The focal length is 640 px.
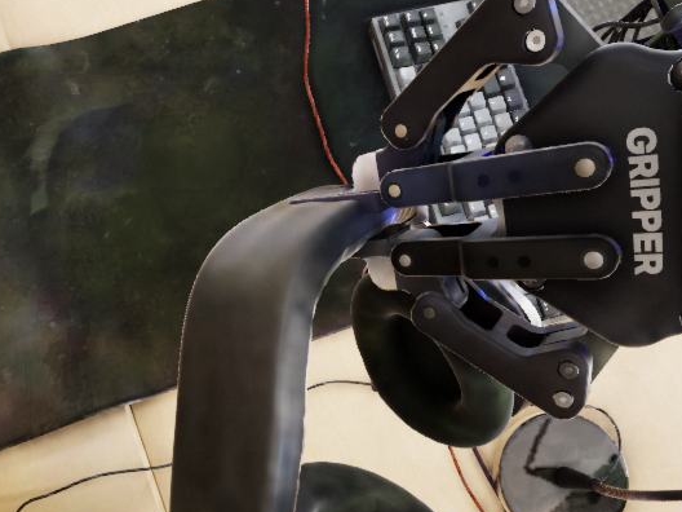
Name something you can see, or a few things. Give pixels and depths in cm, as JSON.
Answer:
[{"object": "black gooseneck stand", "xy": [566, 458], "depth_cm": 60.0}, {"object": "black desk mat", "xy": [23, 223], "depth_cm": 62.7}, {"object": "black headset", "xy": [238, 373], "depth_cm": 17.9}]

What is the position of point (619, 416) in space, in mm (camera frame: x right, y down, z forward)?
(269, 157, 635)

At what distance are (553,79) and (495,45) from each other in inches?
23.12

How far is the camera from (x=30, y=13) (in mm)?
712

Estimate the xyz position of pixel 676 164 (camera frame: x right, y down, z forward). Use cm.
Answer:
(8.4, -2.3, 16.8)

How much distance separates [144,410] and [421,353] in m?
0.366

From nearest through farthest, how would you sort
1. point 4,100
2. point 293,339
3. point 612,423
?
point 293,339, point 612,423, point 4,100

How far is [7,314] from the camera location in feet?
1.980

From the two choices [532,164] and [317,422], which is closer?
[532,164]

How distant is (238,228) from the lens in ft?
0.696

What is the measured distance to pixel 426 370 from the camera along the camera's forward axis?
355mm

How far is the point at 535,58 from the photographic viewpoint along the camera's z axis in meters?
0.173

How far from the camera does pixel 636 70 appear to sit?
166mm

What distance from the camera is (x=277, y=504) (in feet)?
0.565

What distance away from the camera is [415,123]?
0.194 metres

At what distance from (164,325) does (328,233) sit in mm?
473

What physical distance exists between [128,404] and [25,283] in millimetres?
158
